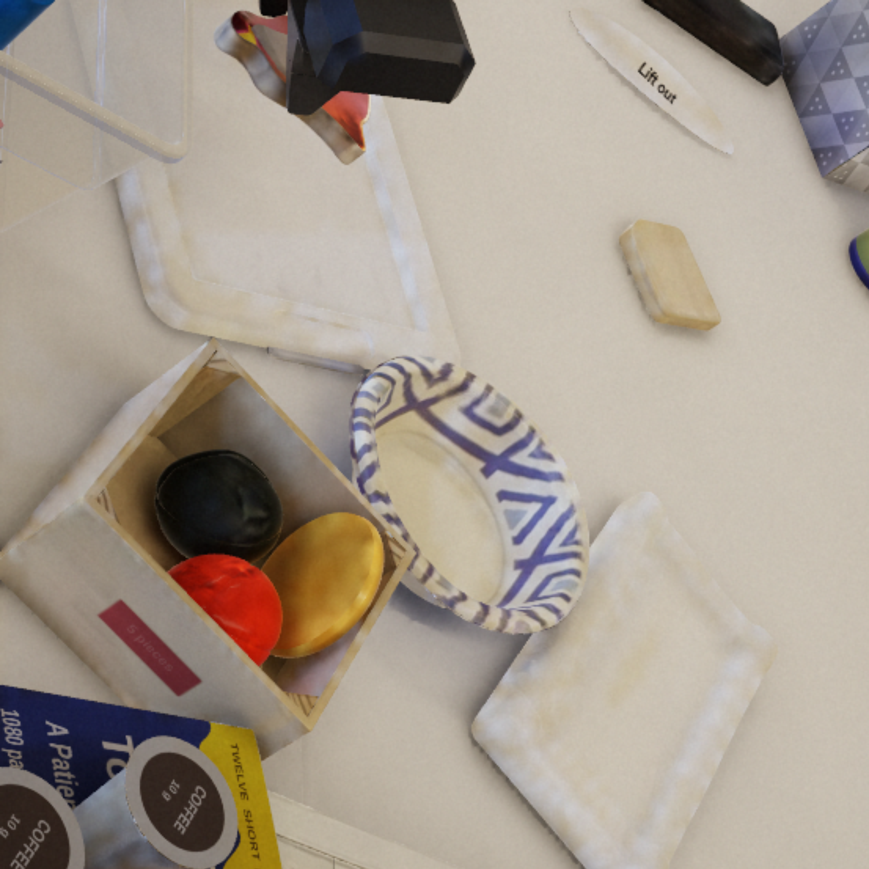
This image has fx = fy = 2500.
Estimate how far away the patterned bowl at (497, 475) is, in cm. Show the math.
Physical size ≈ 14.9 cm
Edge pixels: (400, 356), (538, 631)
Size in pixels = √((538 - 400)² + (631 - 356)²) = 308 px
Distance = focal length × physical size / size in pixels = 2500 × 14.9 / 308 = 120.9 cm
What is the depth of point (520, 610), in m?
1.187
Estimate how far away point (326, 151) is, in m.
1.308
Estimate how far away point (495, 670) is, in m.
1.215
